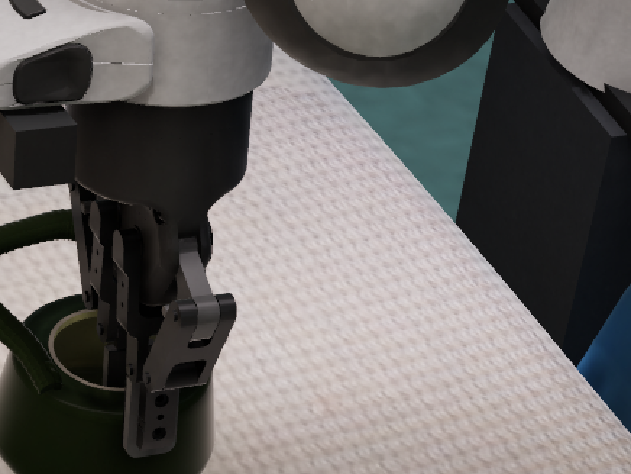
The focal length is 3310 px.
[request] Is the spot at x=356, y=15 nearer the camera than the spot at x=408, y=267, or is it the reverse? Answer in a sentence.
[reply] Of the two, the spot at x=356, y=15 and the spot at x=408, y=267, the one nearest the camera is the spot at x=356, y=15.
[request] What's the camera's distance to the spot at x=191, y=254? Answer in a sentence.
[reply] The photo places the spot at x=191, y=254 at a depth of 1.32 m.
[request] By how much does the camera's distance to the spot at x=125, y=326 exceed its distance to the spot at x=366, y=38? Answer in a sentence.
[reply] The depth of the spot at x=125, y=326 minus the depth of the spot at x=366, y=38 comes out to 0.18 m.
